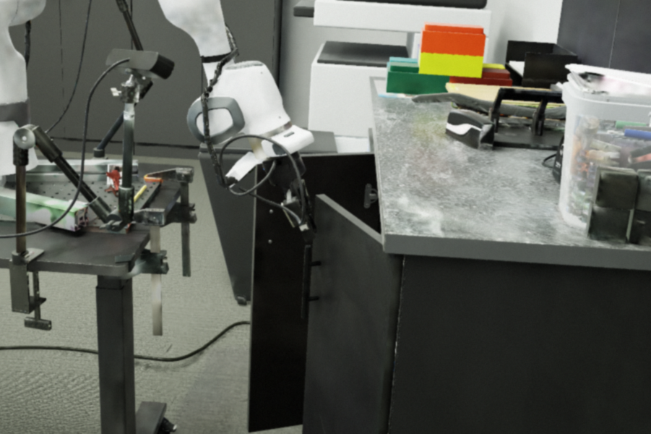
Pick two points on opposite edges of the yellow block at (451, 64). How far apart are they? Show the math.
Real size ≈ 19.3 cm
Edge pixels: (418, 61), (481, 68)
Size in pixels = √((481 − 418)² + (68 − 61)²) = 63 px
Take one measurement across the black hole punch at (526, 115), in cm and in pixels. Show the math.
Real size ≈ 13.9 cm
Edge pixels: (525, 148), (528, 89)
Size in pixels = √((528 − 525)² + (148 − 89)²) = 59 px
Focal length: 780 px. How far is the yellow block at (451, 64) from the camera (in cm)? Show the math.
Distance from the camera = focal length × real size ÷ size in pixels = 780 × 19.3 ÷ 63 = 239.0 cm
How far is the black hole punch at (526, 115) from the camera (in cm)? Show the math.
Distance from the camera = focal length × real size ÷ size in pixels = 780 × 13.9 ÷ 59 = 183.8 cm
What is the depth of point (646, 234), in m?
1.262
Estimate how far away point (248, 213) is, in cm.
277.7
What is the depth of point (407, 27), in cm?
289.2
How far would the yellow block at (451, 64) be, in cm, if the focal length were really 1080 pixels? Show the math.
Distance from the camera = focal length × real size ÷ size in pixels = 1080 × 19.3 ÷ 63 = 330.9 cm
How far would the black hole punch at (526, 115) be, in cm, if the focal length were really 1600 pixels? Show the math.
Distance from the camera = focal length × real size ÷ size in pixels = 1600 × 13.9 ÷ 59 = 376.9 cm
